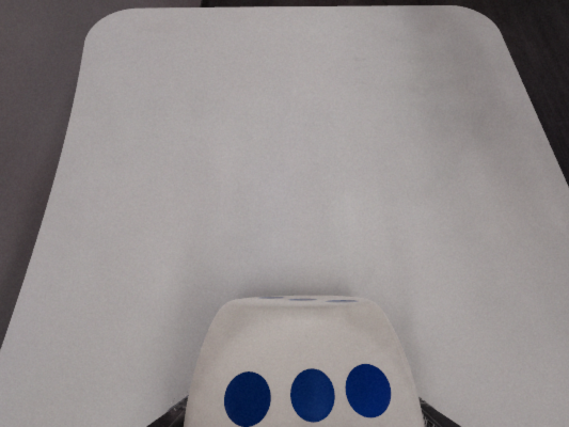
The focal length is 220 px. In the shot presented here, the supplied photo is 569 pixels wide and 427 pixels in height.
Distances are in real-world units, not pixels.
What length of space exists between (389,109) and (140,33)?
0.285m

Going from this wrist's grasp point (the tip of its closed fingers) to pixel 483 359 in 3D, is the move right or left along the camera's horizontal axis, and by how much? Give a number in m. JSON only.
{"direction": "right", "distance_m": 0.126}

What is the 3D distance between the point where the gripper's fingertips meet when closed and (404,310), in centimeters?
9.5

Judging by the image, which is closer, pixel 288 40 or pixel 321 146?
pixel 321 146

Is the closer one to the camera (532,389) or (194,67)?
(532,389)

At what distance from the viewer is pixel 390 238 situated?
0.168m

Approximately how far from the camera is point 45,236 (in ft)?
0.589

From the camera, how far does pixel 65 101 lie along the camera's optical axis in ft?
1.719

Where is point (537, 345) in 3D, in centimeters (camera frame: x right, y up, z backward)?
(17.4, -9.1, -14.1)

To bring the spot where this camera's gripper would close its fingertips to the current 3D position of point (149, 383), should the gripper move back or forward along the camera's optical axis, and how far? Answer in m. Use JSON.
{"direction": "forward", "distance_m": 0.045}

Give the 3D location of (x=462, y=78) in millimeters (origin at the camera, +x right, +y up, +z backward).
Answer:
(184, 138, -215)

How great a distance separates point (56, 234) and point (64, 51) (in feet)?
2.000

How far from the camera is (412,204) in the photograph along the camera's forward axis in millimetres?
175

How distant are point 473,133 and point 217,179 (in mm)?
238

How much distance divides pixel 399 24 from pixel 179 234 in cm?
32.4

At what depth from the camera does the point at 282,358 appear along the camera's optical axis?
75 mm

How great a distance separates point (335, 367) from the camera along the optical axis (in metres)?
0.074

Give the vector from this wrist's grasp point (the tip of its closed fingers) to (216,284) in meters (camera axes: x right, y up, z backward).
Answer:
(-0.058, 0.032, -0.062)

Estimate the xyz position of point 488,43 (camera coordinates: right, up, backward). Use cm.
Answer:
(22.5, 18.7, -22.8)

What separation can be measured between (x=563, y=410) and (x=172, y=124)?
361mm

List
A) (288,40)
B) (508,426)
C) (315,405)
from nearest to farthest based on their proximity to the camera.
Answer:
(315,405), (508,426), (288,40)

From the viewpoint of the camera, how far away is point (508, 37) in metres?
1.131

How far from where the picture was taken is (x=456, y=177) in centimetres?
18.1

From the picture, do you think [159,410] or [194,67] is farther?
[194,67]

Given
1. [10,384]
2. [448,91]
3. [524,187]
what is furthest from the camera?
[448,91]

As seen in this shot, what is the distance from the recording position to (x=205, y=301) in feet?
0.522

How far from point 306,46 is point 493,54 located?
0.201 m
